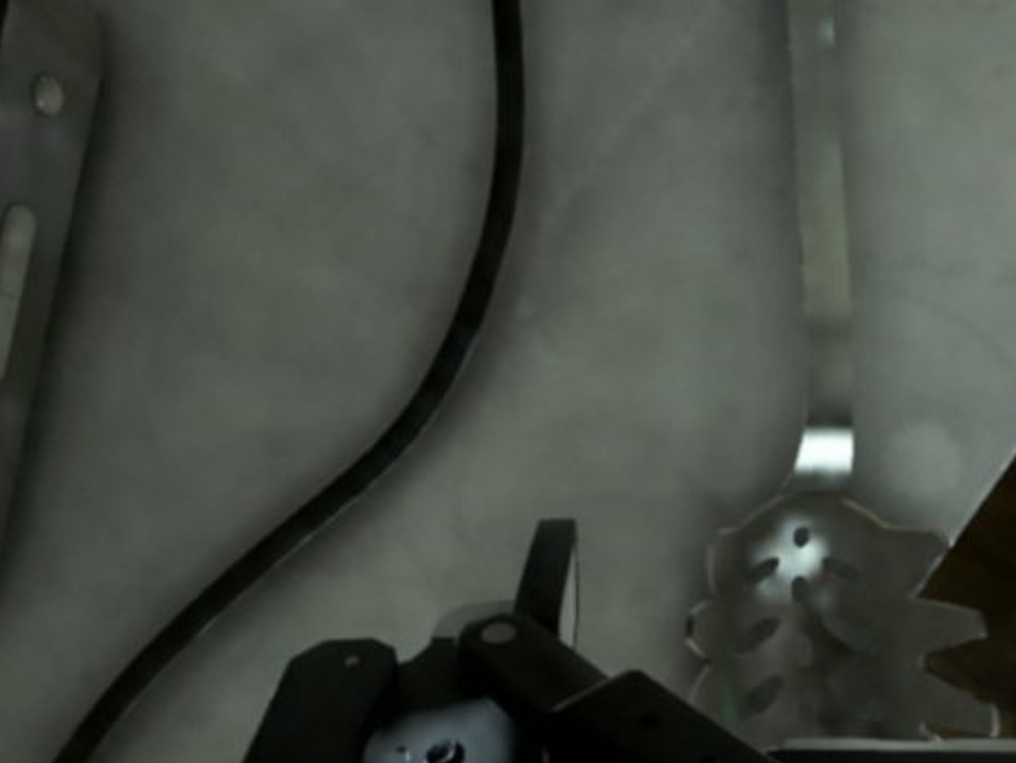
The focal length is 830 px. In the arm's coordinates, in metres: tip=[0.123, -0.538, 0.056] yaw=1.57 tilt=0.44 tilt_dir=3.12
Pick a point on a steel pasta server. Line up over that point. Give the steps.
Steel pasta server: at (819, 495)
Where the gripper would land: (769, 537)
Offset right in the image: about 0.010 m
Offset up in the image: about 0.009 m
Image right, in the arm's axes = (cos(yaw), sin(yaw)) = (cos(1.57), sin(1.57)) = (0.001, 1.000)
Image up, in the arm's axes = (-sin(yaw), cos(yaw)) = (-1.000, 0.001)
Move = offset right * image right + offset up * image up = 0.010 * (0.001, 1.000) + 0.009 * (-1.000, 0.001) = (-0.009, 0.010) m
New position = tip + move = (0.123, -0.538) + (-0.009, 0.010) = (0.114, -0.528) m
Length of the move = sqrt((-0.009)^2 + 0.010^2) = 0.013 m
Lined up before moving (within 0.02 m)? 0.013 < 0.02, so yes
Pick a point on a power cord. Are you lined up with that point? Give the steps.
Power cord: at (504, 60)
Where the gripper would land: (769, 537)
Offset right in the image: about -0.060 m
Offset up in the image: about 0.105 m
Image right, in the arm's axes = (cos(yaw), sin(yaw)) = (cos(1.57), sin(1.57)) = (0.001, 1.000)
Image up, in the arm's axes = (-sin(yaw), cos(yaw)) = (-1.000, 0.001)
Move = offset right * image right + offset up * image up = -0.060 * (0.001, 1.000) + 0.105 * (-1.000, 0.001) = (-0.105, -0.060) m
New position = tip + move = (0.123, -0.538) + (-0.105, -0.060) = (0.018, -0.598) m
Length of the move = sqrt((-0.105)^2 + (-0.060)^2) = 0.121 m
Lined up (within 0.02 m)? 0.121 >= 0.02, so no
